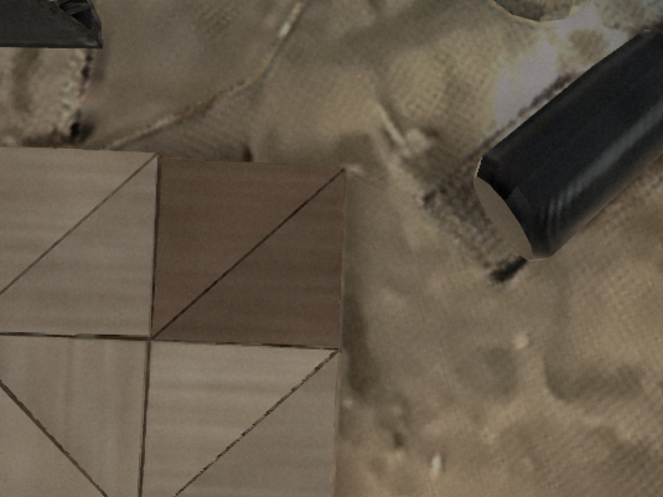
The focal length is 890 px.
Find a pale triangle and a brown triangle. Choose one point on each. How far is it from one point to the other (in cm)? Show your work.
Pale triangle: pixel (102, 373), depth ≈ 23.8 cm
Brown triangle: pixel (265, 293), depth ≈ 24.2 cm
Gap in the image plane ≈ 4.8 cm
Depth gap = 24.2 - 23.8 = 0.4 cm
Straight-line distance = sqrt(gap in the image plane^2 + depth gap^2) = sqrt(4.8^2 + 0.4^2) = 4.8 cm
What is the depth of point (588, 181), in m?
0.22
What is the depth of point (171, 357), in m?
0.24
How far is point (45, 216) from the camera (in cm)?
23.9
